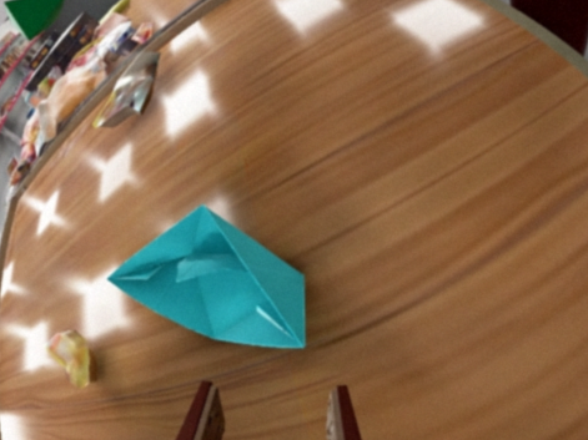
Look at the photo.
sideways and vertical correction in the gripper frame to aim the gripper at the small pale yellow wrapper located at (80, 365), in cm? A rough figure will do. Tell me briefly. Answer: Go 20 centimetres left and 12 centimetres down.
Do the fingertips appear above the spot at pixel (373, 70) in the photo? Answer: No.
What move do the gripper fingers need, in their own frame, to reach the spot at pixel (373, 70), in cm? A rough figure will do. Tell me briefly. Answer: It's 8 centimetres right, 15 centimetres up and 21 centimetres forward.
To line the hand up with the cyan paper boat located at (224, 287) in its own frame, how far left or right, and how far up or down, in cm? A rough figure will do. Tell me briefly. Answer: Move 5 centimetres left and 2 centimetres down.
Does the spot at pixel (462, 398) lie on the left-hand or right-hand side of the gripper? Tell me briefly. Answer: The spot at pixel (462, 398)? right.
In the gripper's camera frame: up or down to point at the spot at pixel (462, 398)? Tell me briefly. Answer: Move the hand down.
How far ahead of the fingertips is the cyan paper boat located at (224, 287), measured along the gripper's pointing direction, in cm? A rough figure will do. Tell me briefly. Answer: Approximately 13 centimetres.
